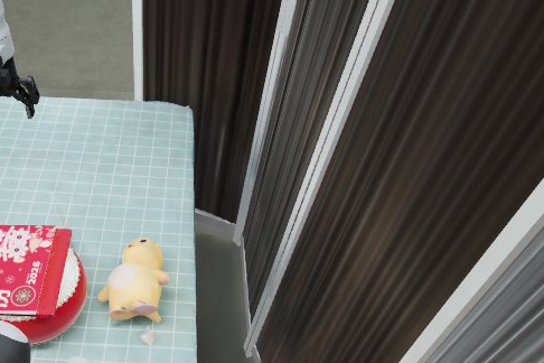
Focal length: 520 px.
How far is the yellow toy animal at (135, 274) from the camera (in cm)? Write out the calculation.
True span ~ 19.3 cm
Edge pixels: (126, 319), (143, 237)
Apparent span = sqrt((143 - 126)**2 + (319 - 237)**2) = 84 px
Depth = focal length * true span / apparent span = 520 * 19.3 / 84 = 119.5 cm
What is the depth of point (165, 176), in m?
1.45
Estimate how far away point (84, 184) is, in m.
1.41
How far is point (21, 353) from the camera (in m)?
0.75
